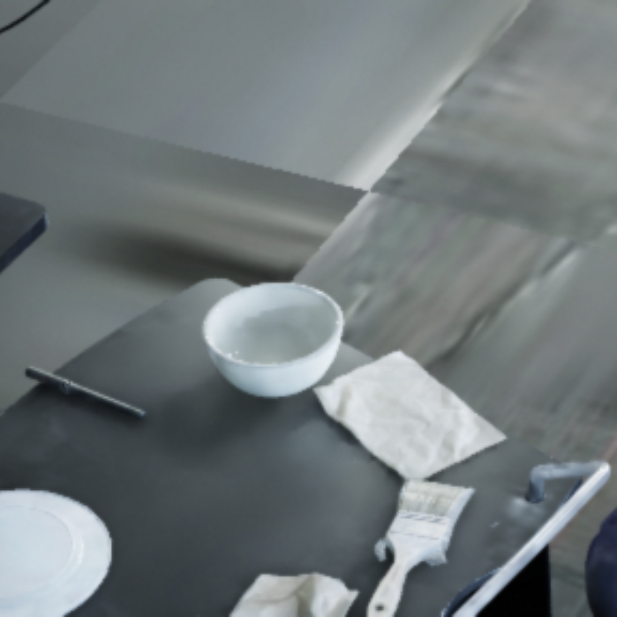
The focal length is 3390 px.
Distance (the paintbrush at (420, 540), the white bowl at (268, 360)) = 0.31 m.
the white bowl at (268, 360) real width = 0.13 m.
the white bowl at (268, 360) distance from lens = 3.21 m.
